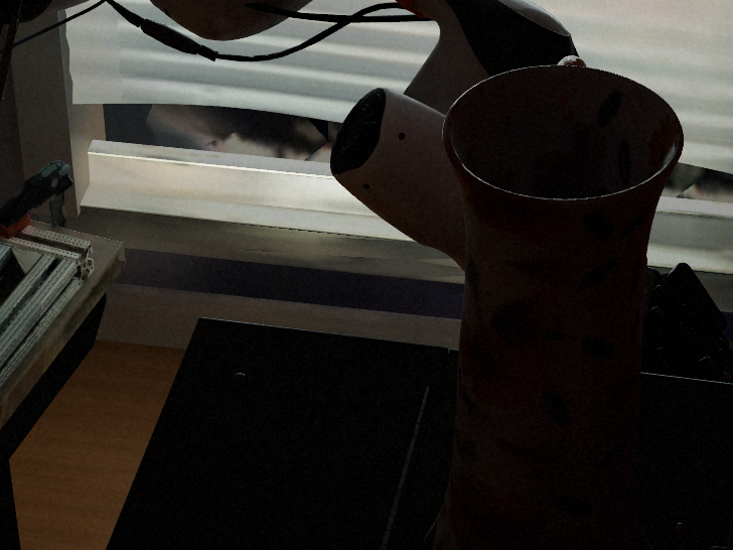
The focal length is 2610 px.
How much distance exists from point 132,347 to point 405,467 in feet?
7.009

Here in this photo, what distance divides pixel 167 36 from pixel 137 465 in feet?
5.259

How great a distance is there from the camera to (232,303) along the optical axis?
12.193 feet

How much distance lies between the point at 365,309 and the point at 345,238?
0.131m

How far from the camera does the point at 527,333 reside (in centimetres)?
143.2

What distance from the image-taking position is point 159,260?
3701mm

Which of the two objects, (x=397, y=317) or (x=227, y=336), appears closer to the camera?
(x=227, y=336)

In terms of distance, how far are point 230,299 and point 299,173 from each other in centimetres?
22.5

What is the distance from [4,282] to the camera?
270.3 centimetres

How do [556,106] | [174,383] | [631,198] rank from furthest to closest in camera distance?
[174,383]
[556,106]
[631,198]

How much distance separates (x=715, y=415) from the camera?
1.719 m

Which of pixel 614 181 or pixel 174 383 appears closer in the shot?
pixel 614 181

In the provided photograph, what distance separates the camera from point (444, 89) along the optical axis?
74.33 inches

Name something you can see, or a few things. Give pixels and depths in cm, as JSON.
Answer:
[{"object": "floral container", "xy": [532, 460], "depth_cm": 148.4}]

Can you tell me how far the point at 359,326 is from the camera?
370.1cm

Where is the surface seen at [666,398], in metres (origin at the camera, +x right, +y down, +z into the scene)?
(0.198, 0.082, 1.733)

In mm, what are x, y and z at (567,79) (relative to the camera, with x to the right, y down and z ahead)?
(112, -109, 1454)

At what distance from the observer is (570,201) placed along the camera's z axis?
135.5cm
